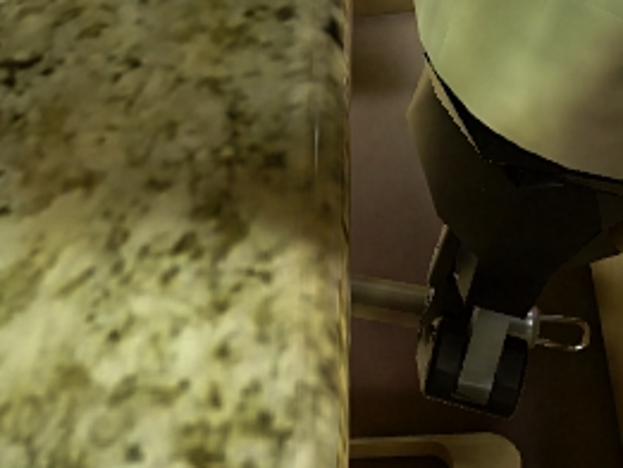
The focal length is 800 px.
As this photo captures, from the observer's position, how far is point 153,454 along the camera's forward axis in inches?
7.08

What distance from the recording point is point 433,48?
0.552 feet

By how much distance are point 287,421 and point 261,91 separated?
103mm

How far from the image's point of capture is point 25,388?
0.193 meters

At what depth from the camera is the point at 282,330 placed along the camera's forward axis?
194 mm

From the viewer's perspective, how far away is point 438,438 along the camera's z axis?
32.8 cm

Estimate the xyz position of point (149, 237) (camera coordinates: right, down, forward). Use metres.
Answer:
(-0.044, 0.001, 0.214)

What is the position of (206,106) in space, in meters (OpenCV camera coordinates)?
(-0.032, -0.038, 0.239)

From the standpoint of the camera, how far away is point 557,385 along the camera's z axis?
1.162 feet

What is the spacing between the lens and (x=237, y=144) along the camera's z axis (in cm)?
22.9

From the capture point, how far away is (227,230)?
212mm

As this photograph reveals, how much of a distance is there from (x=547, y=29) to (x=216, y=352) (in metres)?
0.104

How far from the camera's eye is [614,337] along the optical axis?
34.2 cm

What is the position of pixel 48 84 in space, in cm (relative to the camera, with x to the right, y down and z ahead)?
(-8.5, -4.8, 25.3)

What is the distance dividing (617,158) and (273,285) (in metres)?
0.086

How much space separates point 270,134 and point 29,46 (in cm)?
9.7
